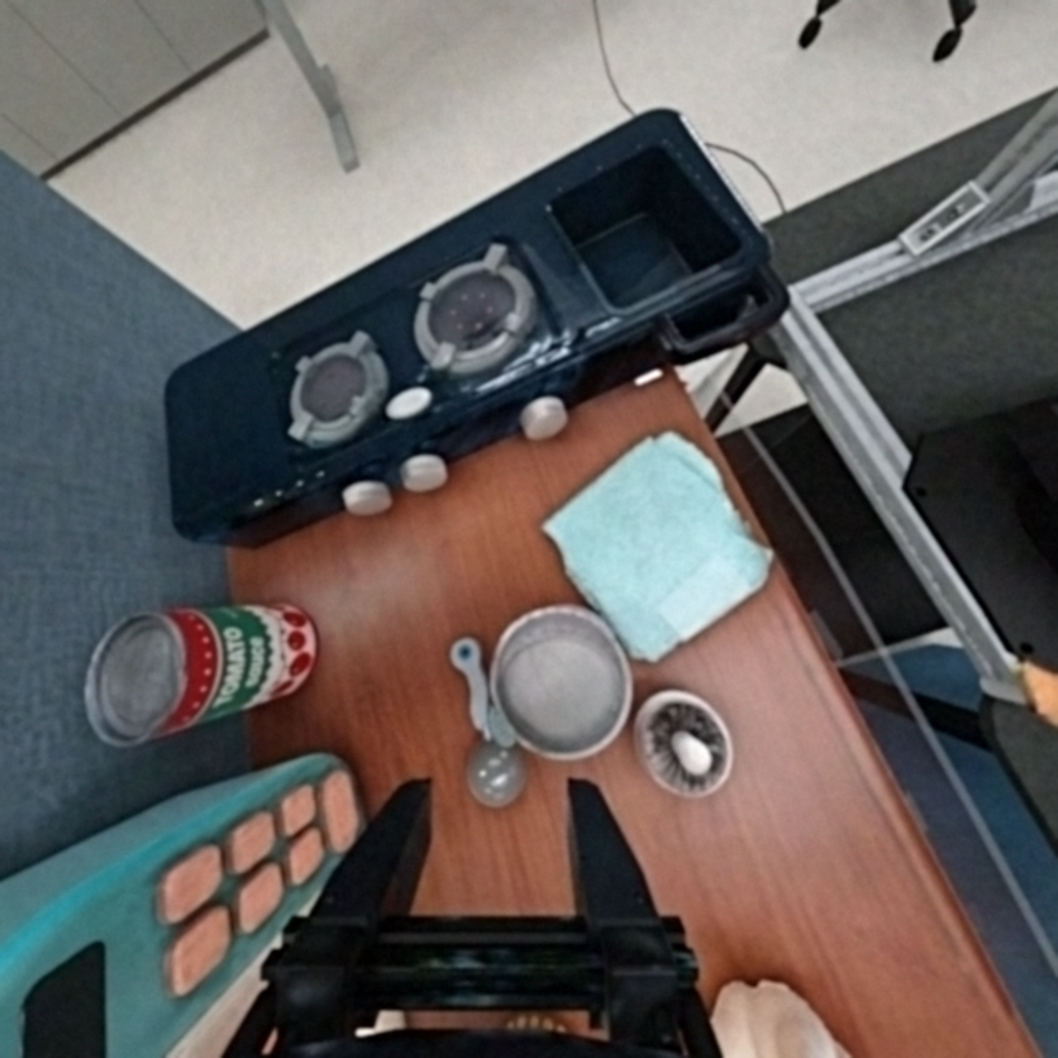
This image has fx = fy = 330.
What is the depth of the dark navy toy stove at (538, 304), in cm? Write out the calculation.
Actual size ≈ 41.8 cm
Edge pixels: (168, 489), (745, 201)
Apparent size = √((745 - 168)² + (489 - 201)²) = 645 px
Depth = focal length · actual size / apparent size = 330 · 41.8 / 645 = 21.4 cm
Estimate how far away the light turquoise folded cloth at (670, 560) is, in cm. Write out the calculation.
Actual size ≈ 10.7 cm
Edge pixels: (605, 473), (715, 619)
Apparent size = √((715 - 605)² + (619 - 473)²) = 183 px
Depth = focal length · actual size / apparent size = 330 · 10.7 / 183 = 19.3 cm
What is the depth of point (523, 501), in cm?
22.9
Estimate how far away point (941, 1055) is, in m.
0.144
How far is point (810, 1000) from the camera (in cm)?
15.6
